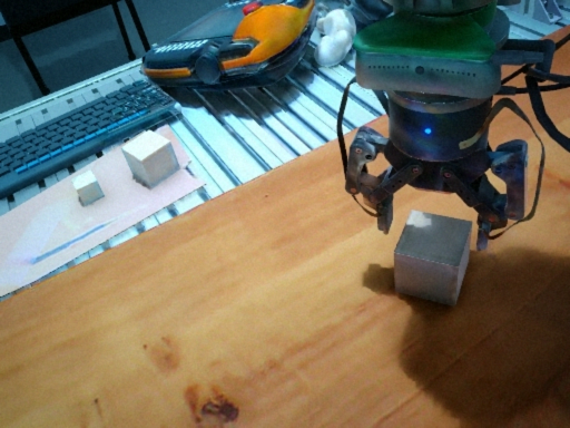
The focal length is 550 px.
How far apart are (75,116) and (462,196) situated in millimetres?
654

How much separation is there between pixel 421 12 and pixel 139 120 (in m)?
0.579

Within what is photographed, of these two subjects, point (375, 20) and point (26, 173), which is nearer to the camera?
point (26, 173)

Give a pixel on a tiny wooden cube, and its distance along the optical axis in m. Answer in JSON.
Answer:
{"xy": [86, 182], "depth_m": 0.712}

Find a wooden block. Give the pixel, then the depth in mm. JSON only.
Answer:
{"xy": [154, 162], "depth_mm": 711}

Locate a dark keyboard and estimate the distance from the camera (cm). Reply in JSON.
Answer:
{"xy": [141, 109], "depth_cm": 84.9}

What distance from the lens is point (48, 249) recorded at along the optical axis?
67.5 centimetres

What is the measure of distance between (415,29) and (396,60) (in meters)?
0.023

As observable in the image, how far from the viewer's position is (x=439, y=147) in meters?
0.393

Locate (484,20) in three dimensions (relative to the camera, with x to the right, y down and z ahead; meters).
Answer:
(0.124, -0.120, 0.339)

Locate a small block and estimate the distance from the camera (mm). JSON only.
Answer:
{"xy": [444, 256], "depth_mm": 490}

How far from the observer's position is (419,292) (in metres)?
0.528

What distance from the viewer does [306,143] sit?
750 mm

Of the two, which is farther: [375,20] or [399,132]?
[375,20]

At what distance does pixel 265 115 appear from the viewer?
816mm

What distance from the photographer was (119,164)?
30.72 inches

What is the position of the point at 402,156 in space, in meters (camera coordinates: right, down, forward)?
(0.095, -0.047, 0.444)

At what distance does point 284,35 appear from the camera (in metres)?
0.776

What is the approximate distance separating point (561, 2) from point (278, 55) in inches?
19.97

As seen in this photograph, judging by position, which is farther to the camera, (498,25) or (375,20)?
(375,20)

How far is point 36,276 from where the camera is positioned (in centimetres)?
64.3
